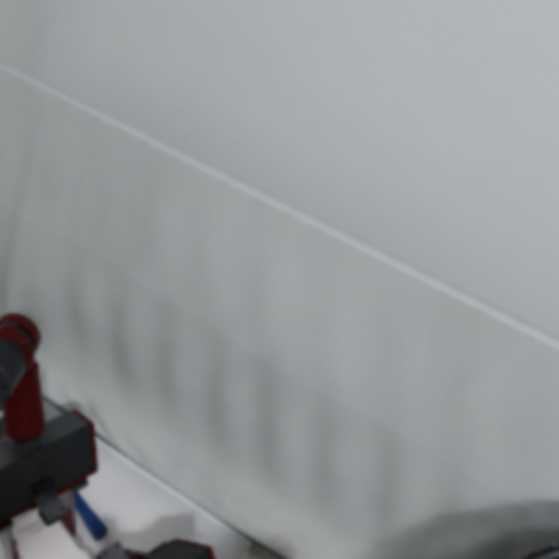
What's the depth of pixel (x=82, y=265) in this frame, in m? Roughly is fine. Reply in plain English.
Pixel (x=82, y=265) sits about 1.08 m away.
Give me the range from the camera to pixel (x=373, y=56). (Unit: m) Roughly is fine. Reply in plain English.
About 0.92 m.
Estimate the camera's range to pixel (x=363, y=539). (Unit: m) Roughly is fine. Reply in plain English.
I'd estimate 1.06 m.
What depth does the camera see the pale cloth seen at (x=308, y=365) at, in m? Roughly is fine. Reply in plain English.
0.95 m or so.
